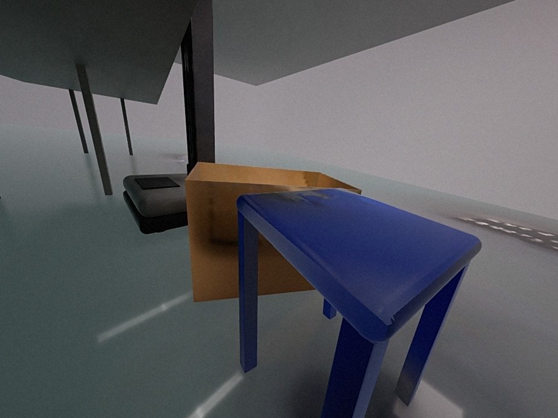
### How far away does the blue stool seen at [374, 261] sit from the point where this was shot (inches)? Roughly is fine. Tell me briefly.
About 7 inches from the camera.

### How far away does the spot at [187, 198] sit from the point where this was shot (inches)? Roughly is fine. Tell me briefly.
About 18 inches from the camera.

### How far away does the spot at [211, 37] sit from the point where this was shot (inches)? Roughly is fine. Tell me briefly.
About 34 inches from the camera.

